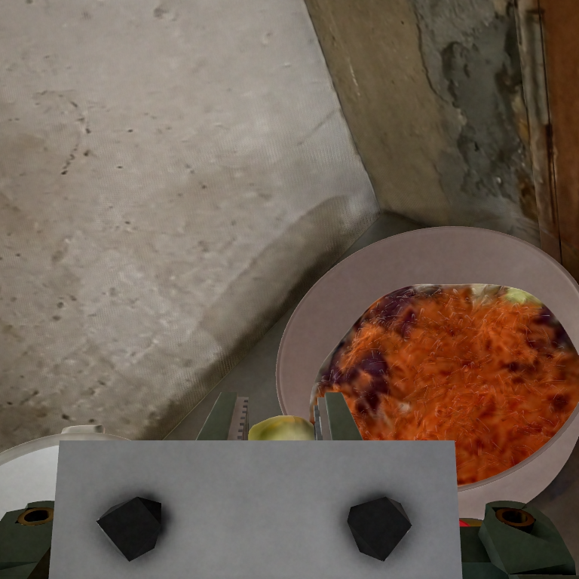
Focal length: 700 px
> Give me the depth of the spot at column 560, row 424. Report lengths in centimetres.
Looks like 55 cm.
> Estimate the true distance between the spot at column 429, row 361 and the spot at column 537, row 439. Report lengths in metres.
approx 0.11 m
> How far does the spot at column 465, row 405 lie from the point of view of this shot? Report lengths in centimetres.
I'd say 56 cm.
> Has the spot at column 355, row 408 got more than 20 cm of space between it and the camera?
Yes.
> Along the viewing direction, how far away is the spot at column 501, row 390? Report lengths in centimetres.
It's about 57 cm away.
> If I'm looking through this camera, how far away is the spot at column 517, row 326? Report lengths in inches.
Estimated at 24 in.
